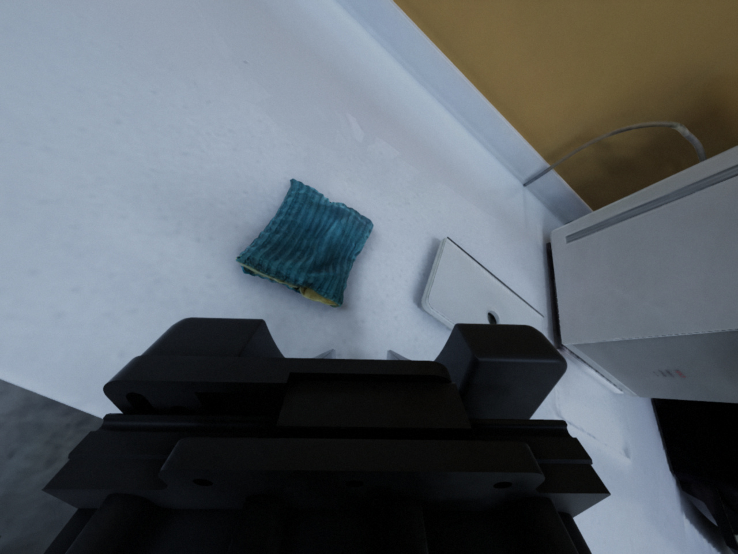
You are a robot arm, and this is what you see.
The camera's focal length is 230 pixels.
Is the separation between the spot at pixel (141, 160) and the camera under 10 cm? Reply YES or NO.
NO

